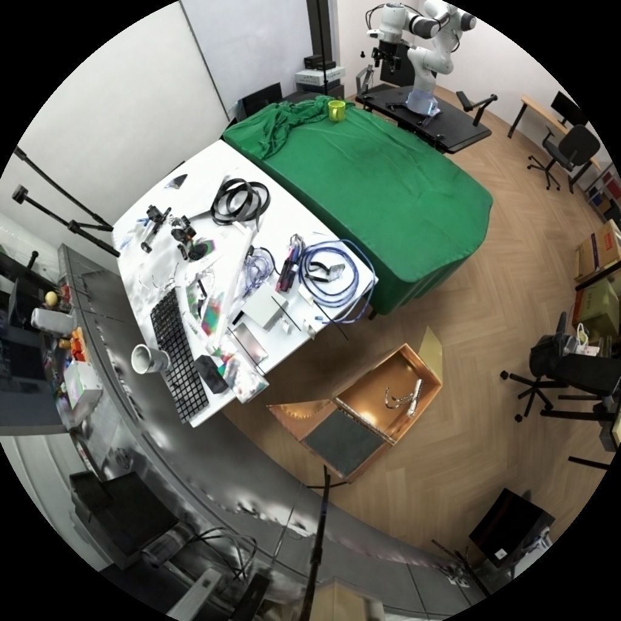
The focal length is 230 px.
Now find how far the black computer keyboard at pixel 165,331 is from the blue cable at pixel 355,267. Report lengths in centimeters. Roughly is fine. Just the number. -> 68
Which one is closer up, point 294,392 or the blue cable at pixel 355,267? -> blue cable at pixel 355,267
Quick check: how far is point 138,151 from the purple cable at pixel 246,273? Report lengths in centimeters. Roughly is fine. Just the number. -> 154
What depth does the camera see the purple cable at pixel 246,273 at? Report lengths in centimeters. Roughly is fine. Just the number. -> 75
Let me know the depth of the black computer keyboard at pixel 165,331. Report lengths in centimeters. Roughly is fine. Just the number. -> 70
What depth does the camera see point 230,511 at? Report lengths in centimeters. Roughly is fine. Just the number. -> 60
